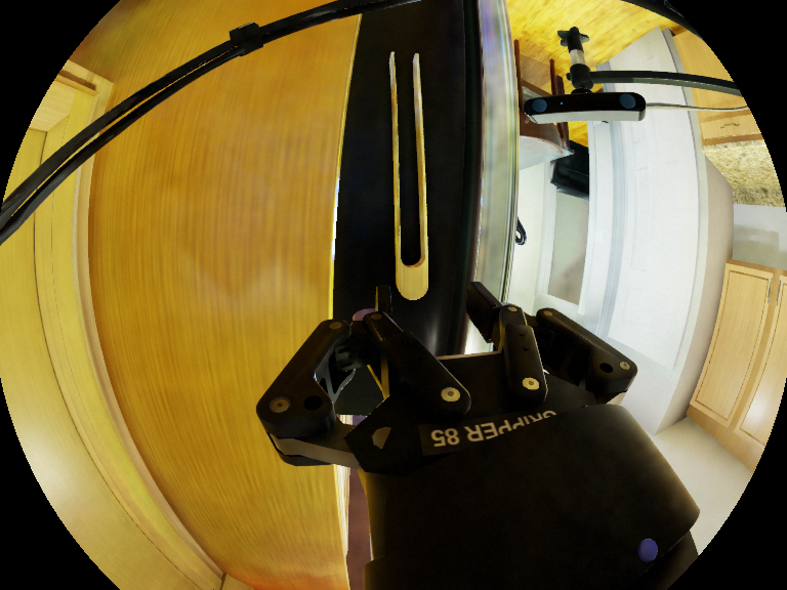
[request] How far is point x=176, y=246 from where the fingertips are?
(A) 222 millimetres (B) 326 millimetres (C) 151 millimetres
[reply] A
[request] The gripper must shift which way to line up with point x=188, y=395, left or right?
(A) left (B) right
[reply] A
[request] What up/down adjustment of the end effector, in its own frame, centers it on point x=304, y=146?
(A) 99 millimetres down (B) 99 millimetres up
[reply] B
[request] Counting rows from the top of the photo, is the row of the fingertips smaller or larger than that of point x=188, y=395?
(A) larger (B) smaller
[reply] B
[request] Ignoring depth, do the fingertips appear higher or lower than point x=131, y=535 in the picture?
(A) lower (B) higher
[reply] B
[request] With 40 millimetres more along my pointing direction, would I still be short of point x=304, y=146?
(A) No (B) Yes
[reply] B
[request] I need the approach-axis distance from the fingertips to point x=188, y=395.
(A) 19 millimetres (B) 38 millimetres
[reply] A
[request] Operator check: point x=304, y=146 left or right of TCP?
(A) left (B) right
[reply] A
